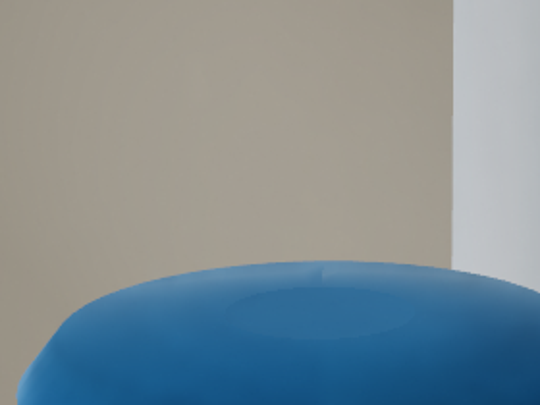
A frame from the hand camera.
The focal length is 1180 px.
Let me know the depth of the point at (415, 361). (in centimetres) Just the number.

11

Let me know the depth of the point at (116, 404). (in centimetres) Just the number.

10

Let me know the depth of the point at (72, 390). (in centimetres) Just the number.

11

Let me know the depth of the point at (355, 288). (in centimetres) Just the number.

13

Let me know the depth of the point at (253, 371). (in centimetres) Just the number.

11

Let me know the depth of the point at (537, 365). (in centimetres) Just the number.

11

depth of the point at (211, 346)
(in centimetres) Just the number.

11

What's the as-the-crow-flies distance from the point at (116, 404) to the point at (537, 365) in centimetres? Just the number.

4

